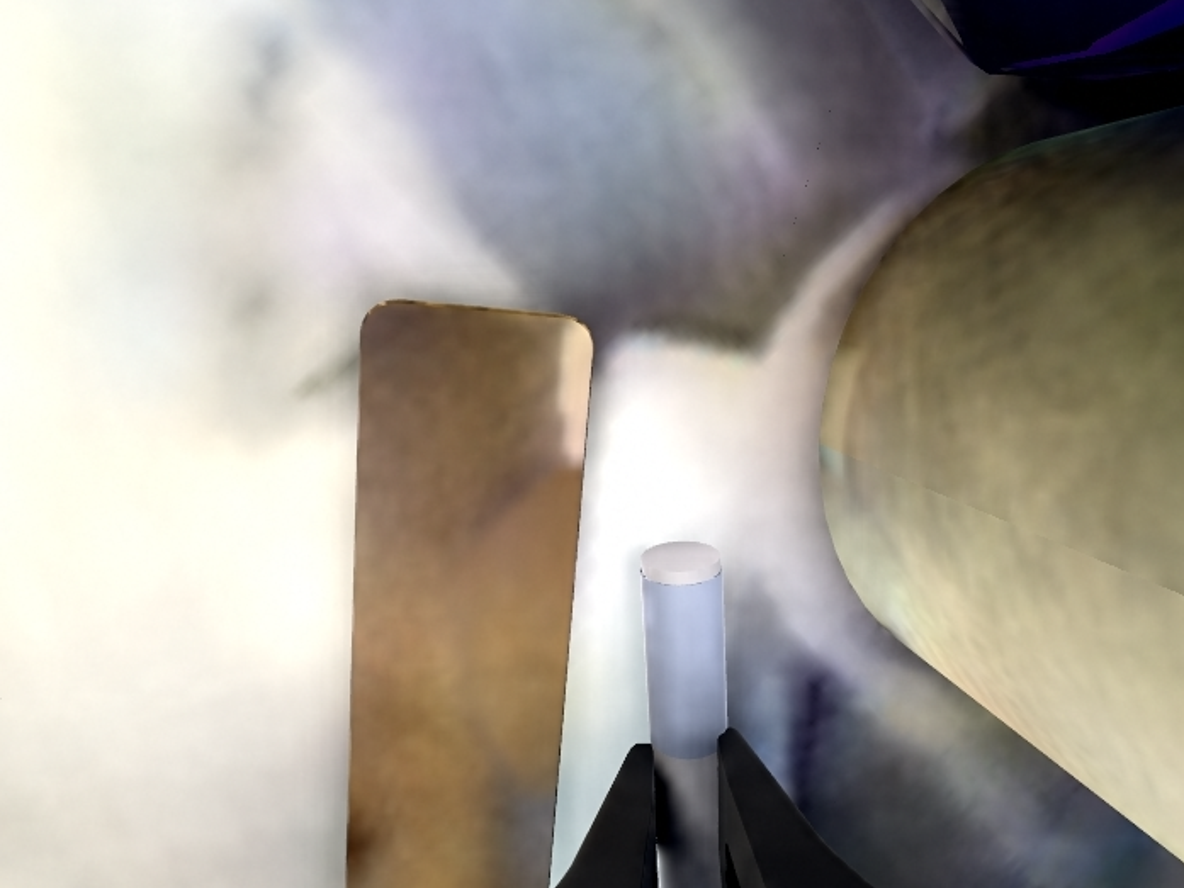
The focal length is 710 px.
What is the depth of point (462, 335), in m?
0.082
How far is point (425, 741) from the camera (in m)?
0.090
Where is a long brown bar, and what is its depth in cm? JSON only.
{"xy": [432, 681], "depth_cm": 8.9}
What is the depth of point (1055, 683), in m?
0.068
